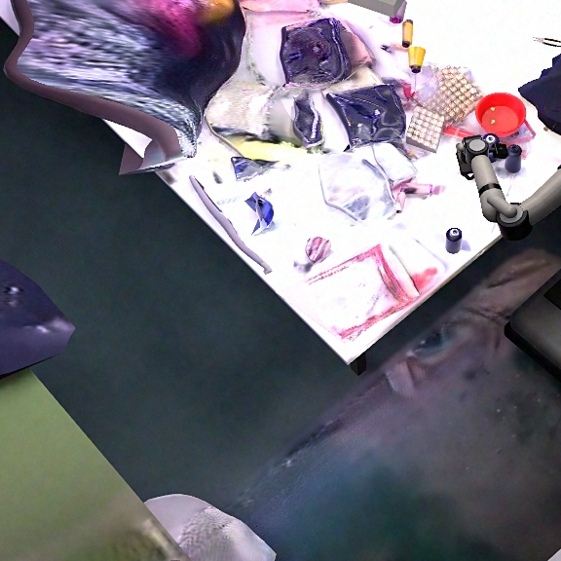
Can you estimate how wide the dark purple packet located at x=307, y=61 actually is? Use a full sentence.
=> The dark purple packet located at x=307, y=61 measures 0.7 feet across.
What is the width of the large flat packet located at x=347, y=308? Use a full sentence.
=> The physical width of the large flat packet located at x=347, y=308 comes out to 1.0 feet.
Report the point-to-point distance between the large flat packet located at x=347, y=308 and the dark purple packet located at x=307, y=61. Use a full sentence.
=> The direct distance between the large flat packet located at x=347, y=308 and the dark purple packet located at x=307, y=61 works out to 3.0 feet.
